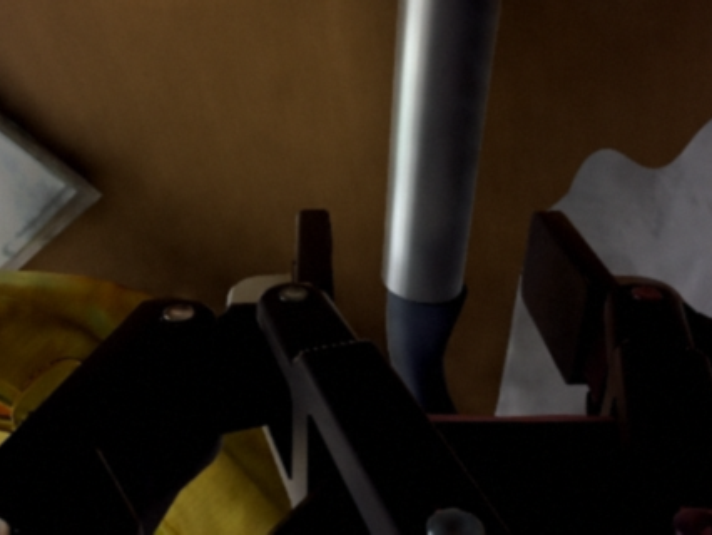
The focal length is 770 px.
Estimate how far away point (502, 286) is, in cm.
25.4
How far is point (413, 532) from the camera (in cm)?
7.6
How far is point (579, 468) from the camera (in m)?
0.09
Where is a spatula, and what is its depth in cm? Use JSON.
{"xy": [452, 101], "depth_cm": 17.3}
